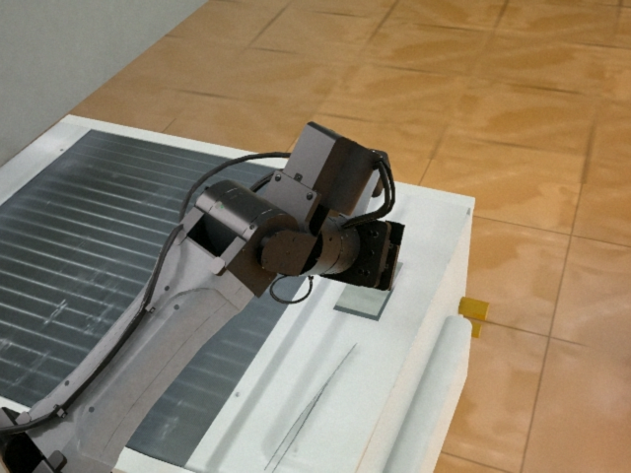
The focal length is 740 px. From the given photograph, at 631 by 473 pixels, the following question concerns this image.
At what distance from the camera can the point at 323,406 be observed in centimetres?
73.7

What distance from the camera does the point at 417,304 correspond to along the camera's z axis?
833 millimetres

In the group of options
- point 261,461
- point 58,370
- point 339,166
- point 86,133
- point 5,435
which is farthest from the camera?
point 86,133

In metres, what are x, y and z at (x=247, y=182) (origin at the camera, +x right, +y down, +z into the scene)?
(-0.094, -0.075, 1.036)

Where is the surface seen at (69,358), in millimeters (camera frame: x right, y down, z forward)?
(-266, 132, 811)

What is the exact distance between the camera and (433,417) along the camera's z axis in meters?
0.853

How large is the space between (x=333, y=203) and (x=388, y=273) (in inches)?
5.41

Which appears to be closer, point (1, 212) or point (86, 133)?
point (1, 212)

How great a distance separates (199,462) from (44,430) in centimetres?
20.2

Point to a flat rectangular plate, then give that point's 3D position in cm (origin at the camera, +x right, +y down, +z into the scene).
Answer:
(389, 294), at (8.5, 6.6, 84.7)

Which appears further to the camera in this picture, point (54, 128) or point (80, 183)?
point (54, 128)

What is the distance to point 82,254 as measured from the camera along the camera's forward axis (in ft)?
3.089

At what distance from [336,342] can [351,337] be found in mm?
17

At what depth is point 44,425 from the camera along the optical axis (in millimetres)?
531

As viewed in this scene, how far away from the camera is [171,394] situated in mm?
764

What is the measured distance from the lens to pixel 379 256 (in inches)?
27.67

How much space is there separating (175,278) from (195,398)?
0.247 metres

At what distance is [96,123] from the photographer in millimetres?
1179
